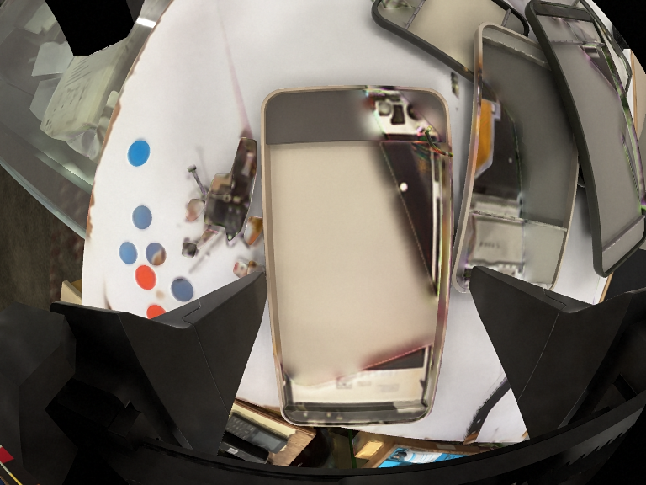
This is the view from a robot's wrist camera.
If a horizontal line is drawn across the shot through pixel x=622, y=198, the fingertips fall below it.
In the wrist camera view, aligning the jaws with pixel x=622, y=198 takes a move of 0.157 metres to the right and 0.043 metres up.
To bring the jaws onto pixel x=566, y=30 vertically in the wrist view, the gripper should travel 0.132 metres up.
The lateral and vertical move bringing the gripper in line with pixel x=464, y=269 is 0.044 metres to the right and 0.002 metres up.
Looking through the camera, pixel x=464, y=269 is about 0.118 metres away.
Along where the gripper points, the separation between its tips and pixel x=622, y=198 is 0.014 metres.
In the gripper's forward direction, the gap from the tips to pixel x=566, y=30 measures 0.025 metres.
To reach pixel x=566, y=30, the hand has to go right.
